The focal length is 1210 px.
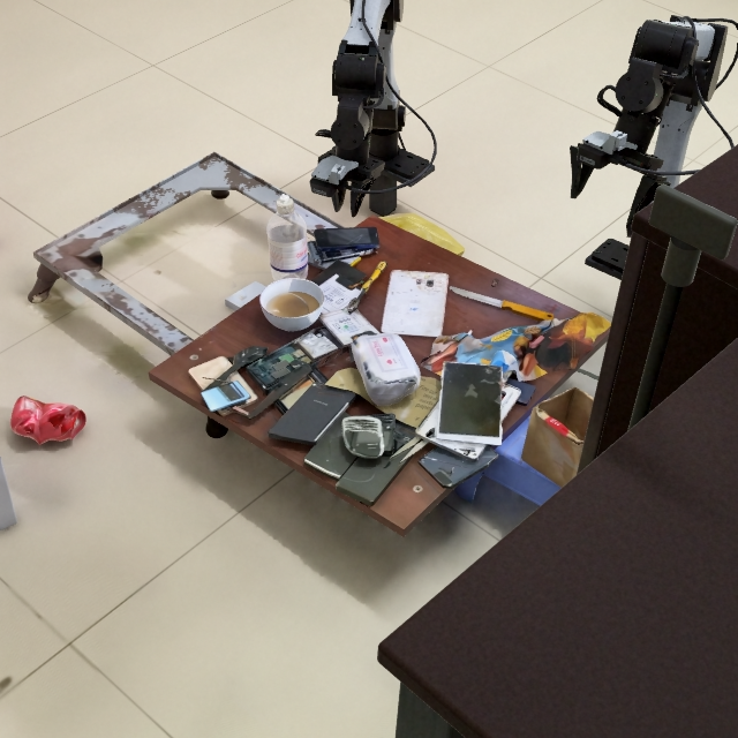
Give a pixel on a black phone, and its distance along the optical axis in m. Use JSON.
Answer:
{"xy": [361, 238], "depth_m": 2.261}

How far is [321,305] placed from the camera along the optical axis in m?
2.067

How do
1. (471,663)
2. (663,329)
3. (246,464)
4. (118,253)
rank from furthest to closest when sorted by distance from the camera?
1. (118,253)
2. (246,464)
3. (663,329)
4. (471,663)

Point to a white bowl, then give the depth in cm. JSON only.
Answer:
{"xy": [290, 295], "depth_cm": 212.6}

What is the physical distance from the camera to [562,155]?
9.123 ft

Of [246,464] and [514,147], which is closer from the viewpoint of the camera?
[246,464]

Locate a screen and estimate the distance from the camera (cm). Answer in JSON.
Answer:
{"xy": [462, 418], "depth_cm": 190.4}

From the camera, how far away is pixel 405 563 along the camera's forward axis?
1.924 metres

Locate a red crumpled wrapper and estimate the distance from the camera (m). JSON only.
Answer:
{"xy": [28, 419], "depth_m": 2.049}

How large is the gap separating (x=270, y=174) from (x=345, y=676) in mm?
1280

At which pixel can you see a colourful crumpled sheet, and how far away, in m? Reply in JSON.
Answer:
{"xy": [550, 336], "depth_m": 2.063}

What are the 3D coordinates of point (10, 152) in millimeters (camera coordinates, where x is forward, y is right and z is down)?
(2711, -801, -483)

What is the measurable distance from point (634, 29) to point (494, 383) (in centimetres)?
165.0

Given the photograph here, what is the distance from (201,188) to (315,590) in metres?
0.958

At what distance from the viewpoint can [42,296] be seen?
7.668ft

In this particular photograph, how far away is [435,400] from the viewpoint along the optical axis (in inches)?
77.21

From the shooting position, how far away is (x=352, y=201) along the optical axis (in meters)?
2.115

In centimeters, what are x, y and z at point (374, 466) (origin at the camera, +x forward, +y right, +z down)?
(184.6, 0.8, 14.8)

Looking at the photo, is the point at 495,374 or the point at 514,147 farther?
the point at 514,147

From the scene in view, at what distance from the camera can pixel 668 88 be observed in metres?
1.756

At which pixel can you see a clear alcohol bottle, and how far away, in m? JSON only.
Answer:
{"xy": [293, 250], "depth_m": 2.127}

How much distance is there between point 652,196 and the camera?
1.806 meters

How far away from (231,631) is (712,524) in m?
0.964
